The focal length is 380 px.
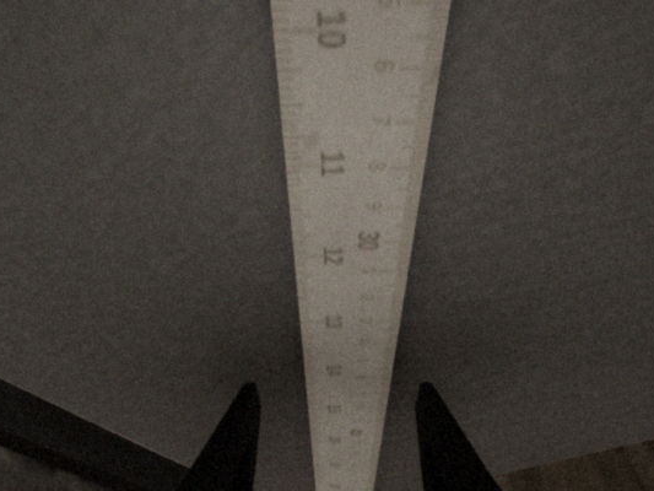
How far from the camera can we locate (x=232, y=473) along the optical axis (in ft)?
0.291

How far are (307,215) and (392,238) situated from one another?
0.022m

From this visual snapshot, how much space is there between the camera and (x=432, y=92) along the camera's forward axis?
7.1 cm

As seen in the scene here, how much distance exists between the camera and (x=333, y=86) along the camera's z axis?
71 mm

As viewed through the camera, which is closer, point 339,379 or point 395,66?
point 395,66

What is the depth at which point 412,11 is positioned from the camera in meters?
0.063

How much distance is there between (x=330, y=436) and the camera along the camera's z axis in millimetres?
159

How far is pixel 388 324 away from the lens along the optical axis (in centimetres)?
11.4

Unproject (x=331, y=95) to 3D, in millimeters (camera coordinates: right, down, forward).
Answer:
(1, -28, 72)

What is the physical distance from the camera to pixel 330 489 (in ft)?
0.641

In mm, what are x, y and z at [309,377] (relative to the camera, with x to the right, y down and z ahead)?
(-6, 45, 132)

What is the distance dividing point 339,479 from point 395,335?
11.3 centimetres

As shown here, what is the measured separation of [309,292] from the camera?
0.106 m

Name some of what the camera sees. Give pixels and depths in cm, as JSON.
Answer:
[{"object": "white ruler", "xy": [360, 107], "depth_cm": 7.3}]

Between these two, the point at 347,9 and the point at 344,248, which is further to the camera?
the point at 344,248

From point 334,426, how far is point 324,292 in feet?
0.252

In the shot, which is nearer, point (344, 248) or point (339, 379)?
point (344, 248)

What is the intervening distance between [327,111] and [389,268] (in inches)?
1.73
